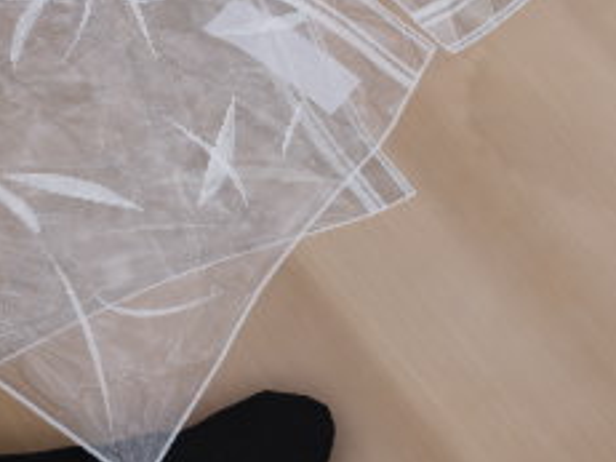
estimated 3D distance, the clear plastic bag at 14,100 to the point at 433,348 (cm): 12.5
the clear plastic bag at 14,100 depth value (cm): 30.4
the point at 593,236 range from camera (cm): 34.3
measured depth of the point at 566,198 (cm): 34.8
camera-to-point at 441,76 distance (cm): 36.0
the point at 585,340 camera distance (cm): 32.7
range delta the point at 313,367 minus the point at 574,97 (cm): -5.3
